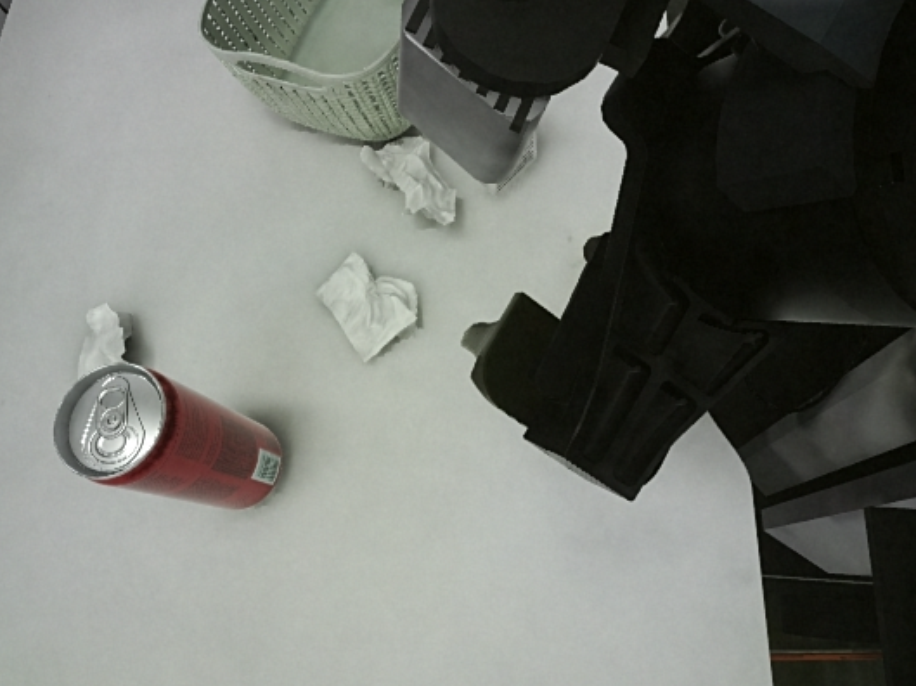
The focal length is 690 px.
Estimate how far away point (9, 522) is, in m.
0.458
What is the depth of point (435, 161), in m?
0.507
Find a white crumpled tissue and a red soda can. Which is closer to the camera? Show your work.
White crumpled tissue: at (400, 163), depth ≈ 49.4 cm
Red soda can: at (238, 454), depth ≈ 37.7 cm
Comparison: 37.7 < 49.4
Answer: red soda can
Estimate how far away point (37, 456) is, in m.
0.471
